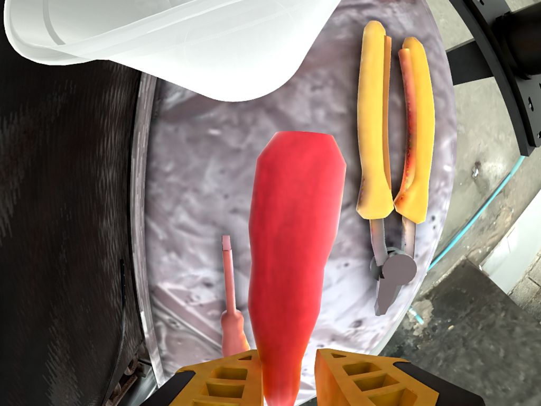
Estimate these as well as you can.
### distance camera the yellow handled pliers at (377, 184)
135 millimetres.

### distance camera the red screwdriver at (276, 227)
50 millimetres.

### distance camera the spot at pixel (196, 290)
179 millimetres.

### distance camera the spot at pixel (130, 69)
114 millimetres.

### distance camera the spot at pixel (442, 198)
154 millimetres.

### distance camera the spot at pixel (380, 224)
144 millimetres.

